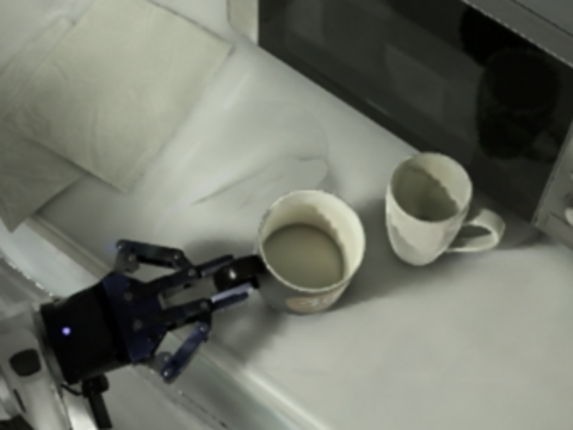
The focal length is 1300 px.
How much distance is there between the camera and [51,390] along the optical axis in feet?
3.289

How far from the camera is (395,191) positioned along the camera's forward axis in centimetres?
114.4

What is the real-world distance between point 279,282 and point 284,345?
0.091 metres

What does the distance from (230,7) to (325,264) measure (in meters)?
0.276

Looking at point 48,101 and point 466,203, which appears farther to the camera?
point 48,101

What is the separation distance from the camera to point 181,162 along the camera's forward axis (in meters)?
1.227

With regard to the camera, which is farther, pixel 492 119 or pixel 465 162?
pixel 465 162

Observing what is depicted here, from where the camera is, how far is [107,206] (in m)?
1.203

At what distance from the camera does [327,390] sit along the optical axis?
1.123 m

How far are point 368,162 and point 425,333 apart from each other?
18.1 cm

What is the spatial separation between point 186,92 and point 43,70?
0.143m

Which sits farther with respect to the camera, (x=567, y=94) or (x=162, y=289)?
(x=162, y=289)

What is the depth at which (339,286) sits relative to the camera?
107.2cm

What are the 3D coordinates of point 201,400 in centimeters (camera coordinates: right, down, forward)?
(-8.7, 19.0, 132.7)

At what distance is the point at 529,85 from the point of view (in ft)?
3.386

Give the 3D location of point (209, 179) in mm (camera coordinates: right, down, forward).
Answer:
(-72, -34, 1219)

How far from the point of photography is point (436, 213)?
1183 millimetres
